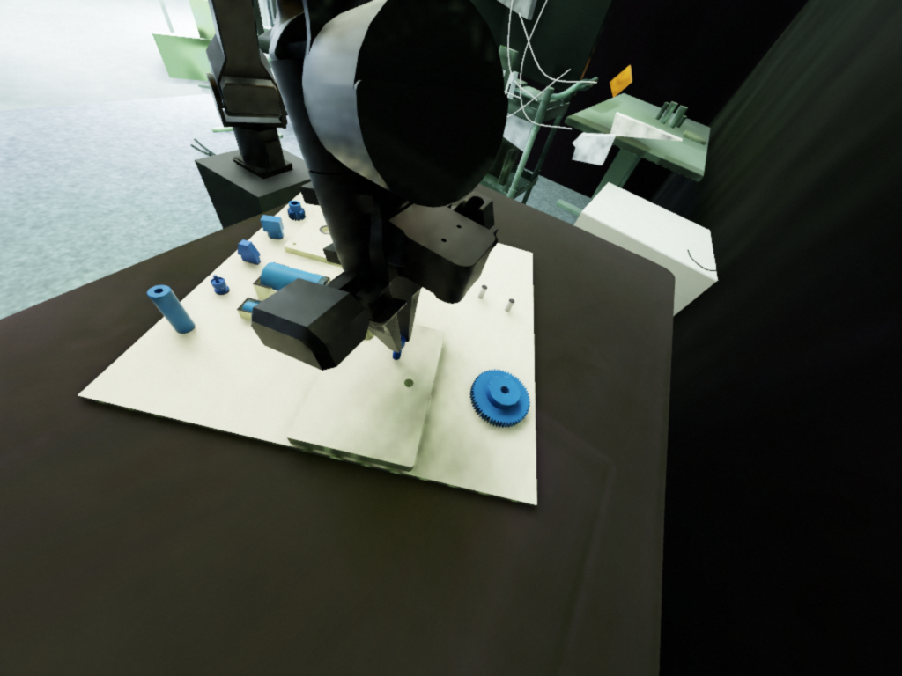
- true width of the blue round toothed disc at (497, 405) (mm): 61
